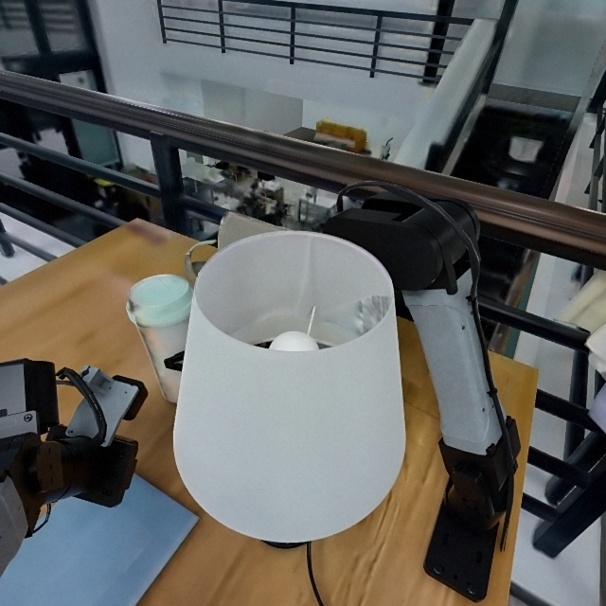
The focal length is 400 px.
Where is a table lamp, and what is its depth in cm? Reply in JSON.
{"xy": [329, 413], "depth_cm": 26.4}
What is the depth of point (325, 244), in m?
0.354
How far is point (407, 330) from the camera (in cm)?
80.4
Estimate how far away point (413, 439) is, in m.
0.614
